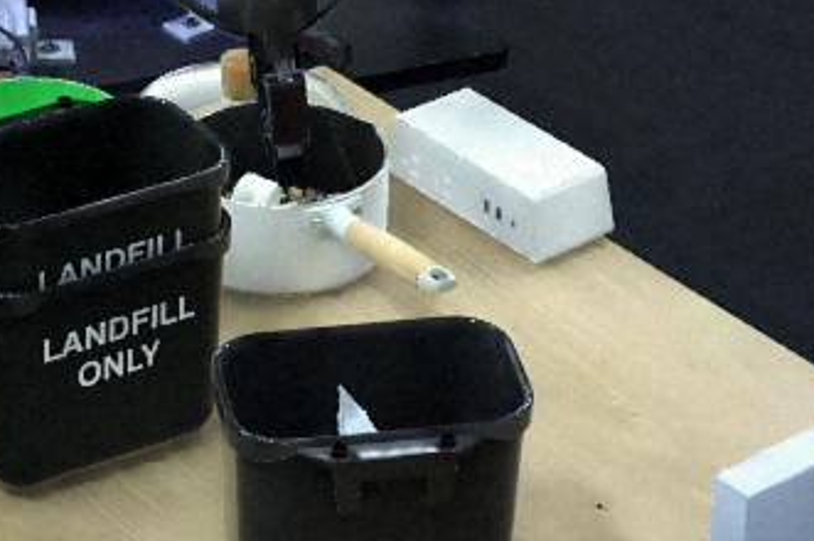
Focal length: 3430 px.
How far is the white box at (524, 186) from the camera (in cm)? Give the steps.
True span ≈ 18.9 cm
Edge pixels: (403, 111), (603, 236)
Span in the image = √((603 - 403)² + (236 - 111)²) = 236 px
Distance from the camera = focal length × true span / span in the image = 3430 × 18.9 / 236 = 274.7 cm
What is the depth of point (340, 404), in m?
2.17
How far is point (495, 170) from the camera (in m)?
2.58
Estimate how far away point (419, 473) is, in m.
2.06
